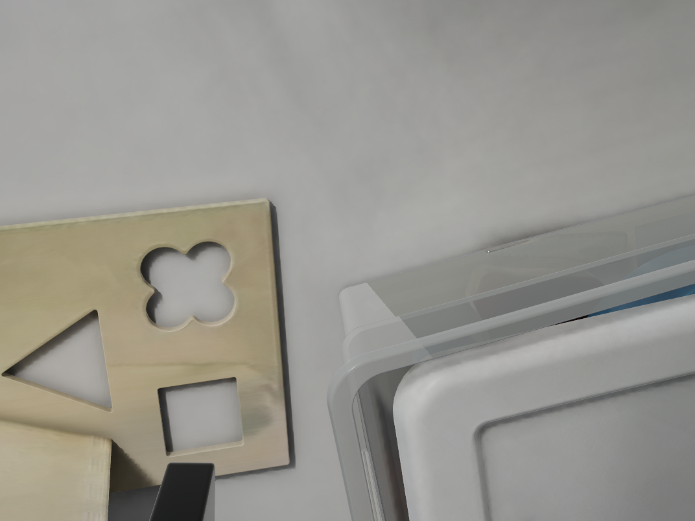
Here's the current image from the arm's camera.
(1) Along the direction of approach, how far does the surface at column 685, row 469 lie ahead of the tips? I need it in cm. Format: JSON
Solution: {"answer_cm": 17.7}
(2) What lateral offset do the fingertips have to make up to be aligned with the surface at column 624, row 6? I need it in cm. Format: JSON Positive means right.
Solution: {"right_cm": 10.8}
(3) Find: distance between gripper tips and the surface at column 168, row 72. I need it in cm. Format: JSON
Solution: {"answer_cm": 26.3}
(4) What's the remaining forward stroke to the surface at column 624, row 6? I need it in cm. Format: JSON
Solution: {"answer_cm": 27.1}
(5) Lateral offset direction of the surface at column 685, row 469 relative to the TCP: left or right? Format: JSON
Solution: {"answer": "right"}
